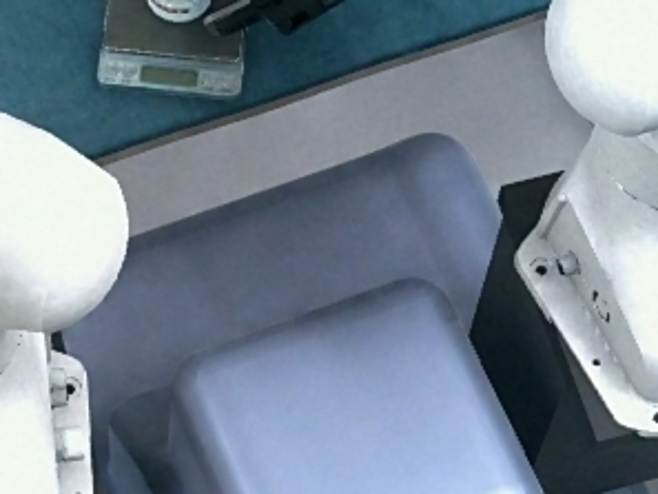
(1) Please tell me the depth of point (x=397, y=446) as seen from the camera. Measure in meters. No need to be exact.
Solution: 1.6 metres
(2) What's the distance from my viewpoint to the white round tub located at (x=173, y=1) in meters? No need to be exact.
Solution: 1.8 metres
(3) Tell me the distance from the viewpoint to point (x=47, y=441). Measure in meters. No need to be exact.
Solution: 1.6 metres
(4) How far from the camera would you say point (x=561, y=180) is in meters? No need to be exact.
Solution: 1.7 metres
